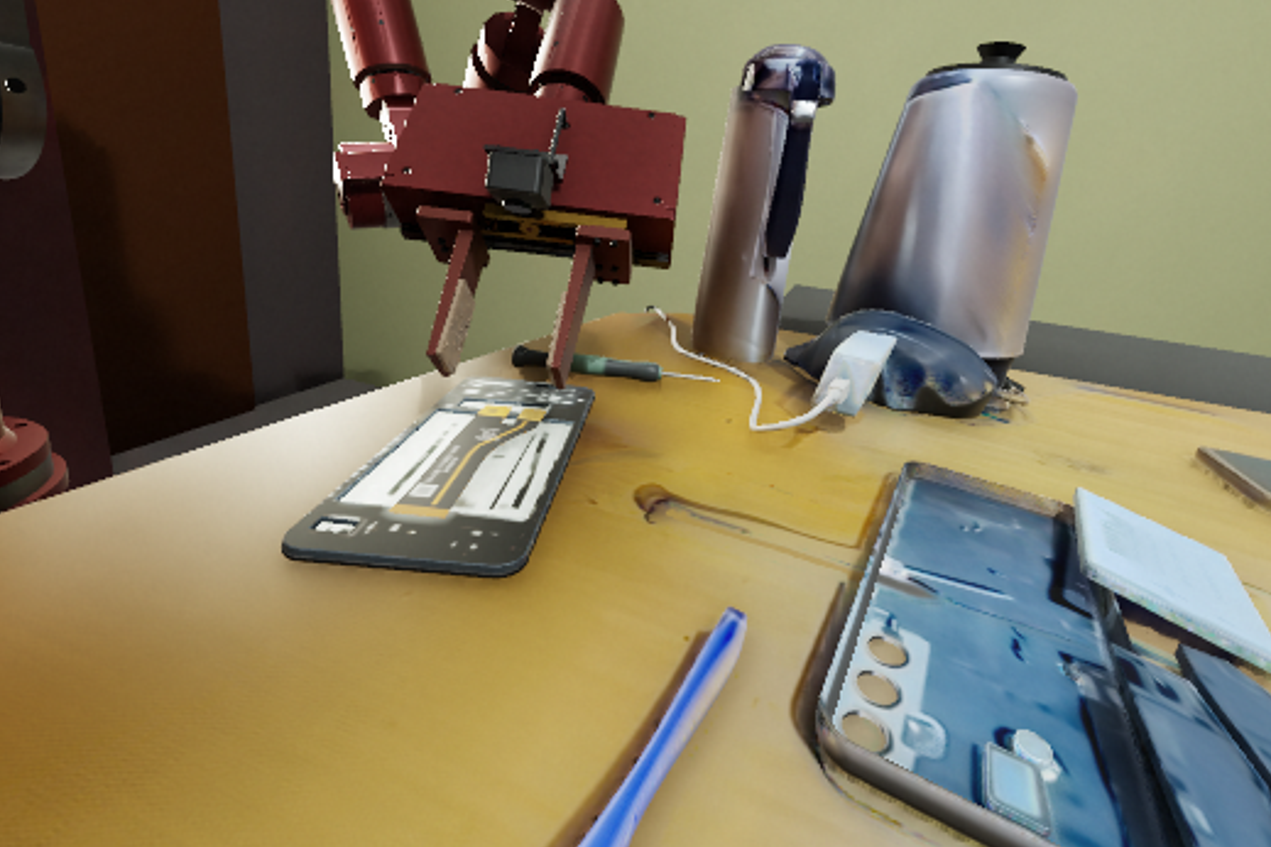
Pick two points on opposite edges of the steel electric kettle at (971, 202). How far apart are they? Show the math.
Physical size ≈ 12.1 cm
Edges: (882, 169), (1050, 231)
Size in pixels = sqrt((1050 - 882)^2 + (231 - 169)^2) = 179 px
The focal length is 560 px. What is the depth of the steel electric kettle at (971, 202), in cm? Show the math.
Distance from the camera = focal length * physical size / size in pixels = 560 * 12.1 / 179 = 37.9 cm
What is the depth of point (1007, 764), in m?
0.13
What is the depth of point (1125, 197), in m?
1.47
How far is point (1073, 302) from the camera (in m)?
1.55
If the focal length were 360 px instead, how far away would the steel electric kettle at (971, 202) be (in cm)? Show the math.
Distance from the camera = focal length * physical size / size in pixels = 360 * 12.1 / 179 = 24.3 cm
